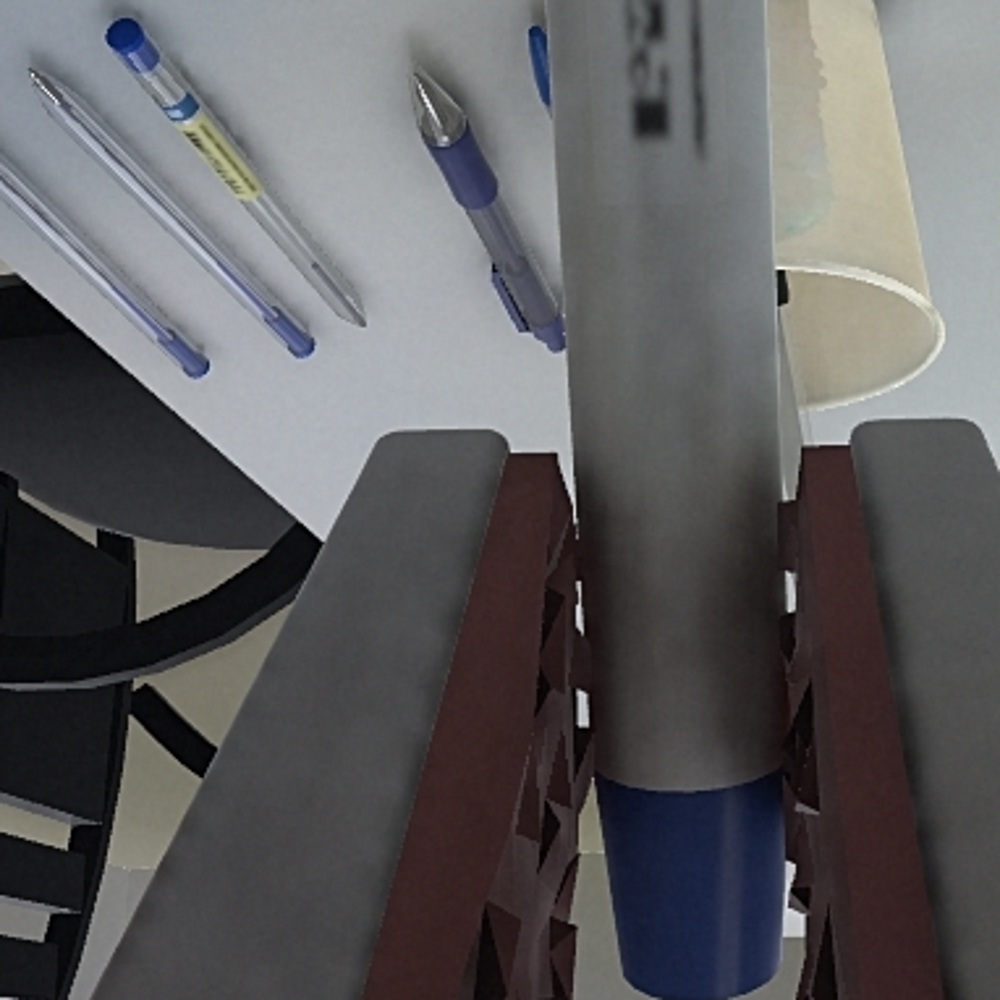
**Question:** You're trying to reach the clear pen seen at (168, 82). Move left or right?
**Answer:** left

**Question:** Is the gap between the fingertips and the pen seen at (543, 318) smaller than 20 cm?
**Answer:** no

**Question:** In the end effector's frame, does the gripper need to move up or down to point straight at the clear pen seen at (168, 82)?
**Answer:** down

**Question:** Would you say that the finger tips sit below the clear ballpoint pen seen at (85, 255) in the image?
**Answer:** yes

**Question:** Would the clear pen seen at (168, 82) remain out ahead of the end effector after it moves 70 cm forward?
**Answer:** no

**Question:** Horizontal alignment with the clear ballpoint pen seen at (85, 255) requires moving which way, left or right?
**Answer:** left

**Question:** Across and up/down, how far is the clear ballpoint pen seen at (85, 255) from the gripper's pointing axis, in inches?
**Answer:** 6.1 to the left and 3.7 down

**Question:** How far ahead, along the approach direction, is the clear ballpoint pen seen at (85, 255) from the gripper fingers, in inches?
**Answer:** 13.8

